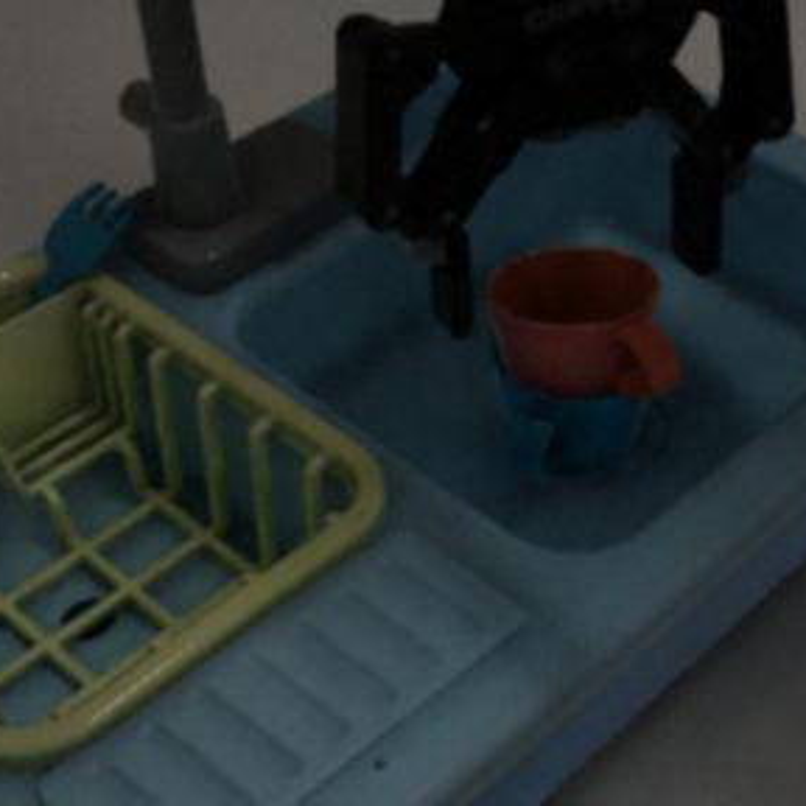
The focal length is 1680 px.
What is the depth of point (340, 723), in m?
0.430
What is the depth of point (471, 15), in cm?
48.6
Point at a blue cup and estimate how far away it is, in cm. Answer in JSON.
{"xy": [589, 437], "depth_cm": 56.6}
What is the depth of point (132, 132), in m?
0.811
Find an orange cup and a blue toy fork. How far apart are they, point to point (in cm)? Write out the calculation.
Orange cup: pixel (544, 331), depth ≈ 53.9 cm
Blue toy fork: pixel (76, 233), depth ≈ 55.8 cm
Gap across the image ≈ 15.9 cm
Depth gap = 55.8 − 53.9 = 1.9 cm
Distance = √(gap across the image² + depth gap²) = √(15.9² + 1.9²) = 16.0 cm
